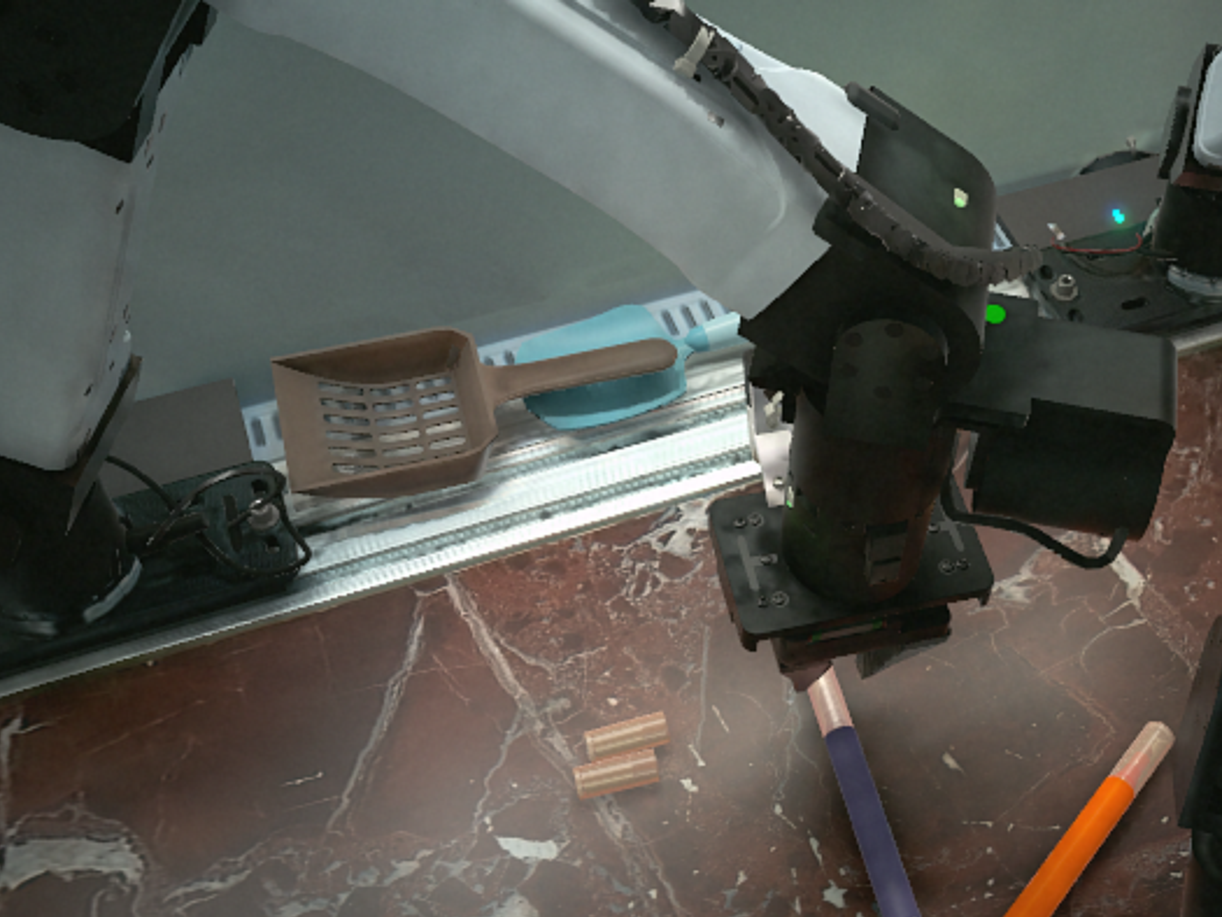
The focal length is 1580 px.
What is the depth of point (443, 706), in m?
0.71
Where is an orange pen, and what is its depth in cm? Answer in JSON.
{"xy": [1116, 790], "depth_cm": 68.9}
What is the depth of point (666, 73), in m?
0.43
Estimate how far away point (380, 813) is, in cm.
68.2
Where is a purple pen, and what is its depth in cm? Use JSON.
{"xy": [841, 745], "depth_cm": 69.6}
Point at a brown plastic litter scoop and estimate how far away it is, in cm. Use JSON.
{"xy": [401, 359], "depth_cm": 81.3}
